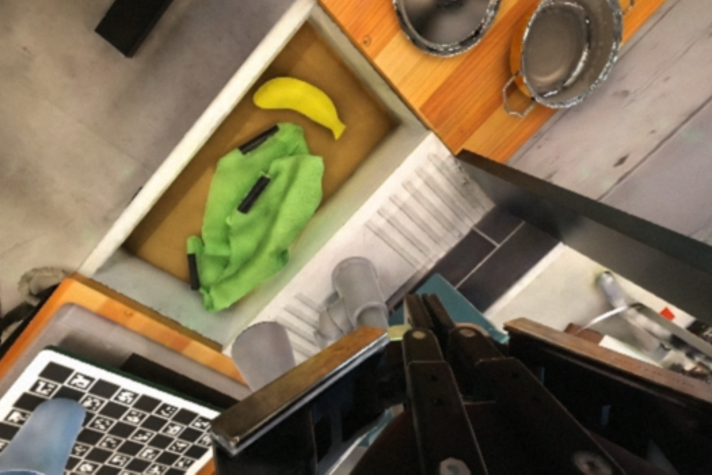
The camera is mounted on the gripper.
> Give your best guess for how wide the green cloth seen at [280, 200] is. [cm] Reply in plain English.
To fit around the green cloth seen at [280, 200], the fingers should spread 10.9 cm.
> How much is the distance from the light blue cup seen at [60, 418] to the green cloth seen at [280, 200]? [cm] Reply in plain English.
A string stretched from the light blue cup seen at [60, 418] to the green cloth seen at [280, 200] would measure 26.9 cm.
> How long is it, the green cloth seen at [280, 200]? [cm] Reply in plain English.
Measured end to end, the green cloth seen at [280, 200] is approximately 24.4 cm.
